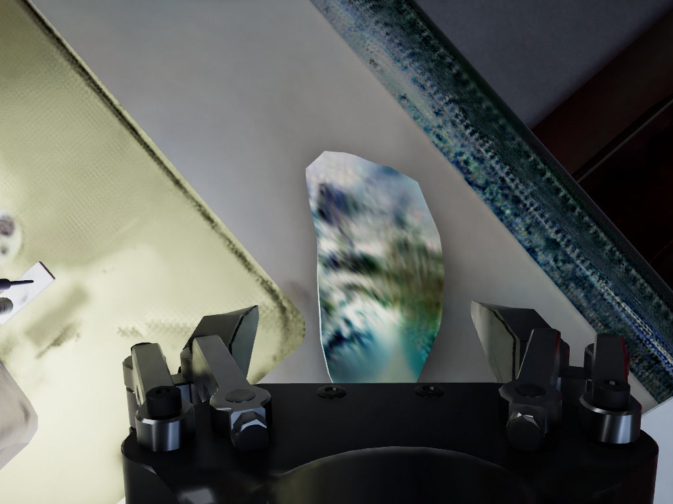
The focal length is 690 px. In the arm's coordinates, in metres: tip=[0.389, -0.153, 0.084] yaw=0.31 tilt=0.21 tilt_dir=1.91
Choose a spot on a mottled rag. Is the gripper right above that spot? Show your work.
Mottled rag: pixel (383, 343)
Going straight down, the gripper lands at: (363, 303)
Error right in the picture ≈ 0.007 m
Error up in the picture ≈ -0.015 m
Picture right, in the arm's axes = (cos(yaw), sin(yaw)) = (cos(0.31), sin(0.31)) = (0.952, 0.305)
Picture up, in the arm's axes = (-sin(yaw), cos(yaw)) = (-0.305, 0.952)
Move = error right · picture right + error up · picture up = 0.007 · (0.952, 0.305) + (-0.015) · (-0.305, 0.952) = (0.011, -0.012) m
Goal = tip + move = (0.389, -0.153) + (0.011, -0.012) = (0.400, -0.165) m
Length of the move = √(0.011² + (-0.012)²) = 0.016 m
Lined up (within 0.02 m)? 0.016 < 0.02, so yes
